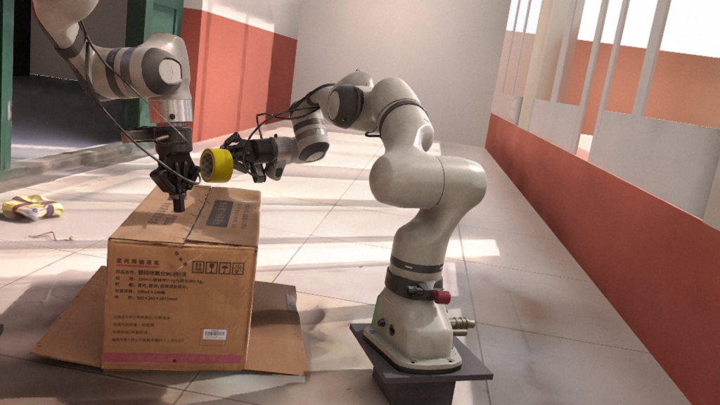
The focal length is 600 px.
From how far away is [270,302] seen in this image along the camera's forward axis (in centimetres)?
159.9

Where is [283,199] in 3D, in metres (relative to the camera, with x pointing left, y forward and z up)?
(0.370, 2.866, 0.015)

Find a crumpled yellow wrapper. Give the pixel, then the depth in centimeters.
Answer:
(20, 210), 200.2 centimeters

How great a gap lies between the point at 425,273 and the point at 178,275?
48.3 cm

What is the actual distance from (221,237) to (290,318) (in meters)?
0.40

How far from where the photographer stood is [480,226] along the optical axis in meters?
2.87

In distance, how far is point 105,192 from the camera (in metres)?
2.54

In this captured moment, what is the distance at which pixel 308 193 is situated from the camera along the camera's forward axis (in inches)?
121.50

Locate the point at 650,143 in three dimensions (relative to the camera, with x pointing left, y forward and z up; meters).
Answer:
(-0.908, 1.868, 0.184)

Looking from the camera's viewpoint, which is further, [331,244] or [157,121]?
[331,244]

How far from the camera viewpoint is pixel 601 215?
225.1 centimetres

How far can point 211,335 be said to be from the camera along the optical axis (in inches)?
47.53

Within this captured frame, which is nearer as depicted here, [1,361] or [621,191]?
[1,361]

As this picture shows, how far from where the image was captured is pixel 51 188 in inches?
97.51

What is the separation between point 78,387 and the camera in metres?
1.12

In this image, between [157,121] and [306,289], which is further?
[306,289]

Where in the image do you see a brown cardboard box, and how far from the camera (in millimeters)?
(135,306), 1157 millimeters

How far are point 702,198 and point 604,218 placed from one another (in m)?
0.75

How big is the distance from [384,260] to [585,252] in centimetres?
84.5
